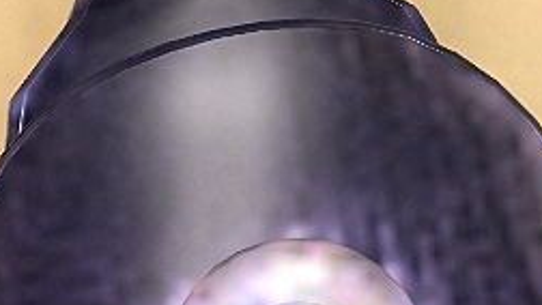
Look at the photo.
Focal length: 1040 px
> What distance separates the point at 44,265 from the camera (inches)? Answer in JSON.
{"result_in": 3.9}
> The point at 26,187: more than 9.9 inches from the lens or not? Answer in JSON.
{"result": false}
> how far is the point at 44,265 from the point at 351,41 in real life
Use inches. Answer in JSON.
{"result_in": 1.5}
> How far away does the point at 441,39 sit from the point where this was shot (inches)? Answer in JSON.
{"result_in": 6.8}
> How far away from the viewer does the point at 351,41 sit (inches)? Answer in JSON.
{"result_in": 4.2}
> From the camera, how far is the point at 261,28 (inches)? Answer in JSON.
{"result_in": 4.2}
> Can you tell how far the point at 454,209 is from the camera (inches)? Answer in JSON.
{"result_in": 4.1}
